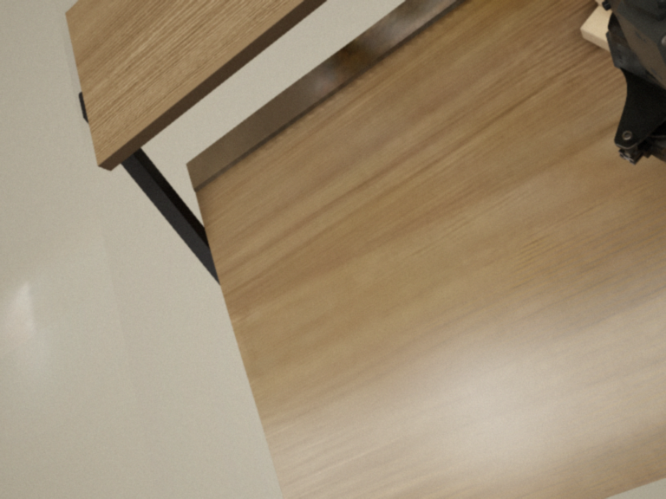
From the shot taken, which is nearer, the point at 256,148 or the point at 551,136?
the point at 551,136

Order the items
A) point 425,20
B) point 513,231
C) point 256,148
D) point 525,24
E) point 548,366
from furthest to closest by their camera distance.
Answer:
point 256,148 → point 425,20 → point 525,24 → point 513,231 → point 548,366

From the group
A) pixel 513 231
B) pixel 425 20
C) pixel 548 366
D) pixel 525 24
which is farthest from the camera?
pixel 425 20

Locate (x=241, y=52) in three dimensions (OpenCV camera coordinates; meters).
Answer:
(-0.074, -0.160, 0.486)

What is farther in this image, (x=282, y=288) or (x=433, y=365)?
(x=282, y=288)

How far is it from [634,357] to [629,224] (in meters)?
0.10

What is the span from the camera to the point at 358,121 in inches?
22.63

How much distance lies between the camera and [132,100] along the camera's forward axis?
1.779 ft

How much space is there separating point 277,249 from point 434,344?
18.8 centimetres

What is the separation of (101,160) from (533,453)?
43.9 cm

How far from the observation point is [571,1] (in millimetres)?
493

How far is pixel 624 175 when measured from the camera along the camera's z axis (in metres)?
0.44

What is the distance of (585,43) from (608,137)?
0.08m

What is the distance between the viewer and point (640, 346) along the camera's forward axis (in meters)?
0.42

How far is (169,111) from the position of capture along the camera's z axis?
20.37 inches

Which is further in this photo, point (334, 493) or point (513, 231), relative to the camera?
point (334, 493)

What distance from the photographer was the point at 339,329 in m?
0.54

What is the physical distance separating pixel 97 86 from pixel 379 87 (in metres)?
0.27

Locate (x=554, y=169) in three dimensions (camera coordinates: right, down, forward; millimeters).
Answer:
(174, -63, 471)

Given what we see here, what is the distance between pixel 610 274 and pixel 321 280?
246 millimetres

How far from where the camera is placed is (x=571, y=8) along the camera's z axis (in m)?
0.49

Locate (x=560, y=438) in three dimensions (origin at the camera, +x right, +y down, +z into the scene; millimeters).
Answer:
(163, 136, 430)

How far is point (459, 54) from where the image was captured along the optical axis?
53.5 centimetres
